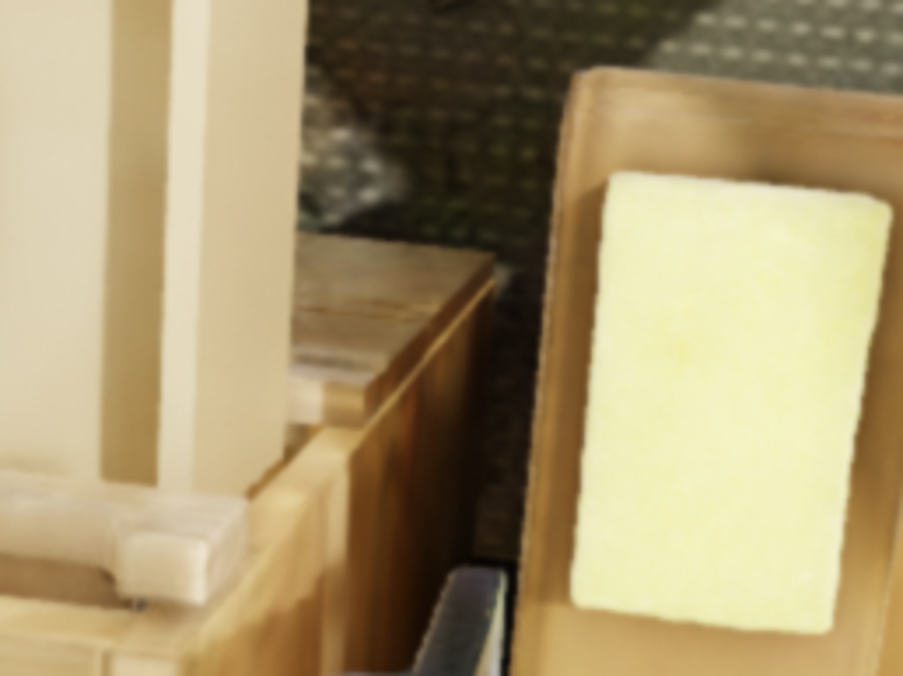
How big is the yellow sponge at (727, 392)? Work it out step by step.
Actual size ≈ 11.4 cm
Edges: (702, 623), (751, 182)
Size in pixels = √((751 - 702)² + (623 - 182)²) = 444 px
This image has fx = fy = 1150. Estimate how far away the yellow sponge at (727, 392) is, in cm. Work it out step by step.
Distance = focal length · actual size / size in pixels = 1150 · 11.4 / 444 = 29.5 cm
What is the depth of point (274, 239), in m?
0.437
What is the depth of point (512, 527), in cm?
105.1
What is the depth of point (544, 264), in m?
1.006
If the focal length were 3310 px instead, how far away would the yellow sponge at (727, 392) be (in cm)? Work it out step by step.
Distance = focal length · actual size / size in pixels = 3310 · 11.4 / 444 = 85.0 cm
